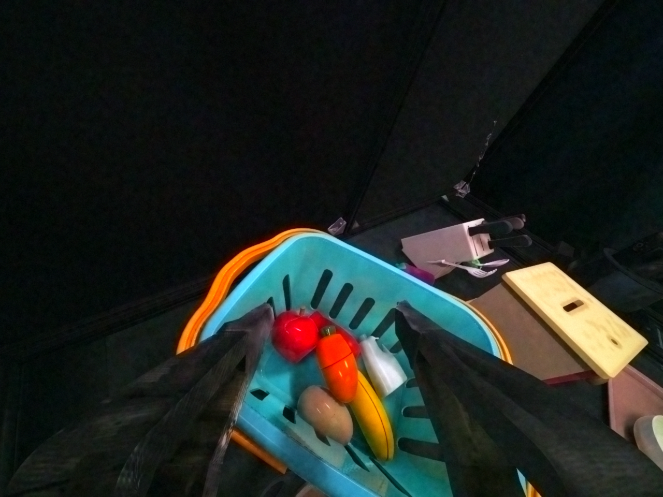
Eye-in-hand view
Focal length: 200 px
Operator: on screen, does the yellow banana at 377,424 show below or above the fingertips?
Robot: The yellow banana at 377,424 appears below the fingertips in the frame.
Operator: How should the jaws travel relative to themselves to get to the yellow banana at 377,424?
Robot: To get to the yellow banana at 377,424: 0.05 meters right, 0.17 meters down and 0.02 meters forward.
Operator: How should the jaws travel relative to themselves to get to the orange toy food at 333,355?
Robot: To get to the orange toy food at 333,355: 0.00 meters right, 0.12 meters down and 0.06 meters forward.
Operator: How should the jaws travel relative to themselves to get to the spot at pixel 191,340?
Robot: To get to the spot at pixel 191,340: 0.10 meters left, 0.04 meters down and 0.02 meters forward.
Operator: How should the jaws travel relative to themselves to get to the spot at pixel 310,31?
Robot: To get to the spot at pixel 310,31: 0.02 meters left, 0.16 meters up and 0.16 meters forward.
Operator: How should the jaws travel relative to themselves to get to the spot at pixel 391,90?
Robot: To get to the spot at pixel 391,90: 0.08 meters right, 0.14 meters up and 0.24 meters forward.
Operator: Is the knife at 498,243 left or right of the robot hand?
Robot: It's right for the knife at 498,243.
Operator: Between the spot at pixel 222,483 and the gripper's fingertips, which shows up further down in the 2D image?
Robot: The spot at pixel 222,483 is further down in the 2D image.
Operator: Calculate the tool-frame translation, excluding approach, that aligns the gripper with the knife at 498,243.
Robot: To line the gripper up with the knife at 498,243 in its own frame, it should move 0.28 meters right and 0.07 meters down.
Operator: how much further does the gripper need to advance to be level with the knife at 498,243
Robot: The knife at 498,243: 0.23 meters.
